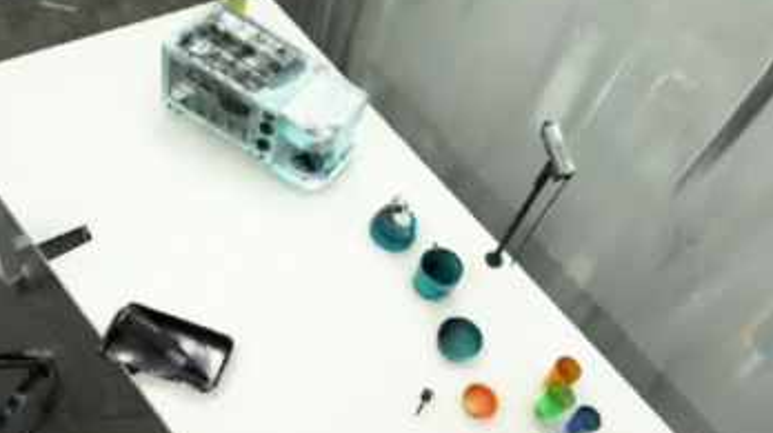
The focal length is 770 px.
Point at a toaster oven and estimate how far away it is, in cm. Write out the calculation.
Pixel: (254, 114)
Edges: (169, 36), (352, 152)
Size in pixels = √((352 − 169)² + (152 − 36)²) = 217 px
Real size ≈ 49.8 cm
Distance = focal length × real size / size in pixels = 770 × 49.8 / 217 = 176.7 cm
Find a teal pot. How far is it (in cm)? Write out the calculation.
Pixel: (434, 285)
Edges: (423, 297), (450, 250)
Size in pixels = √((450 − 423)² + (297 − 250)²) = 54 px
Real size ≈ 12.9 cm
Distance = focal length × real size / size in pixels = 770 × 12.9 / 54 = 183.9 cm
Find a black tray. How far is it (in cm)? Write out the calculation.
Pixel: (129, 351)
Edges: (108, 326), (224, 366)
Size in pixels = √((224 − 108)² + (366 − 326)²) = 123 px
Real size ≈ 24.1 cm
Distance = focal length × real size / size in pixels = 770 × 24.1 / 123 = 150.9 cm
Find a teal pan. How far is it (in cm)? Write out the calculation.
Pixel: (458, 336)
Edges: (435, 339), (481, 339)
Size in pixels = 481 − 435 = 46 px
Real size ≈ 10.9 cm
Distance = focal length × real size / size in pixels = 770 × 10.9 / 46 = 182.5 cm
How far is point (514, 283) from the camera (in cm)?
194.4
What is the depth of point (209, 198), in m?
1.817
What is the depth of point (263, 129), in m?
1.772
